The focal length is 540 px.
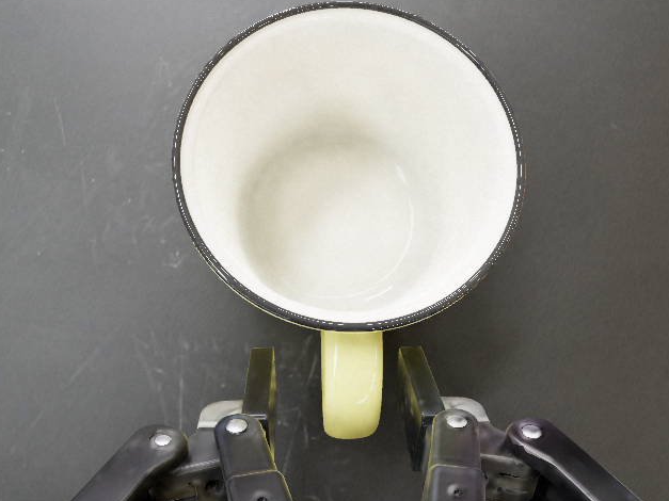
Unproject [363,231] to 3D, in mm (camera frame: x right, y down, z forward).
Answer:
(12, -8, 218)

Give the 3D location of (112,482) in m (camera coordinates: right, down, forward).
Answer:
(-0.048, 0.050, 0.103)

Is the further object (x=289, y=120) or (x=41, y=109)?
(x=41, y=109)

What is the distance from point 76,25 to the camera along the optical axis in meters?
0.24

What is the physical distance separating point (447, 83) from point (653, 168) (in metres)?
0.14

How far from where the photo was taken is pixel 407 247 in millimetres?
217

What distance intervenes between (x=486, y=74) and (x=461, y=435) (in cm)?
9.8

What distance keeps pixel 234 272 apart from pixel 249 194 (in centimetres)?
8.5

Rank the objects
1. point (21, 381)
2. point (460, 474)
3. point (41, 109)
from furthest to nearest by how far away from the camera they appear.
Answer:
point (41, 109), point (21, 381), point (460, 474)

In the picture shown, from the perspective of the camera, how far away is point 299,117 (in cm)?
20.6

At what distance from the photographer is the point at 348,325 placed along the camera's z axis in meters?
0.13

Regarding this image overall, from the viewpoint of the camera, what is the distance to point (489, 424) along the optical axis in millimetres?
136

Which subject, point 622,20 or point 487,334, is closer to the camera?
point 487,334

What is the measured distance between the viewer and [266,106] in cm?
18.3

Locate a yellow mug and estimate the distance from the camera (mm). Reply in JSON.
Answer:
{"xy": [372, 200], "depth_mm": 220}

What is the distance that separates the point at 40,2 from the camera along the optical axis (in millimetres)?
240

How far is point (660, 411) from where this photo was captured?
0.701ft

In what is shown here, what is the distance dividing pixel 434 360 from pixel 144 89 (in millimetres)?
175
